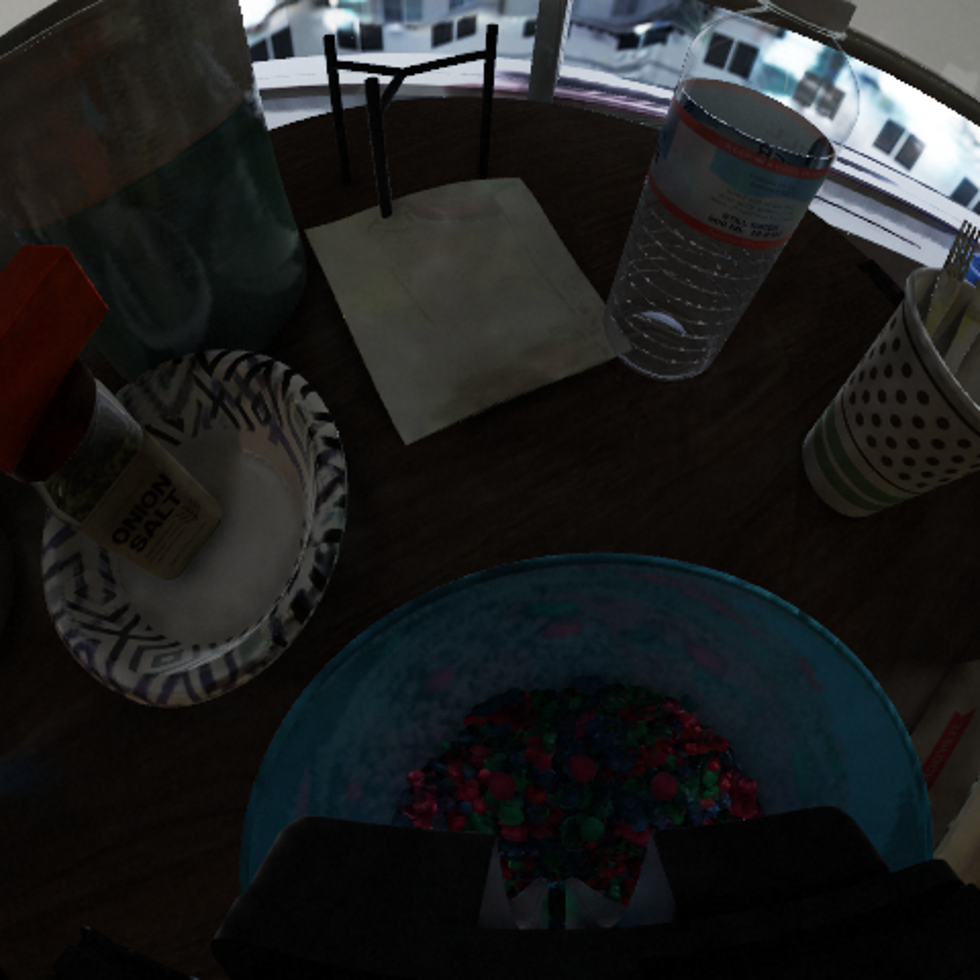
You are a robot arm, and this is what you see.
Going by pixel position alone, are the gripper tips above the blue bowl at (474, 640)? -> No.
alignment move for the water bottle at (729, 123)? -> Right: 5.6 centimetres, up: 22.3 centimetres.
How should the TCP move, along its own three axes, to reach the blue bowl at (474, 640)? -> Left: 2.1 centimetres, up: 6.8 centimetres, forward: 2.8 centimetres.
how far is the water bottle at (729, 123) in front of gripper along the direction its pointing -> 4.6 centimetres.
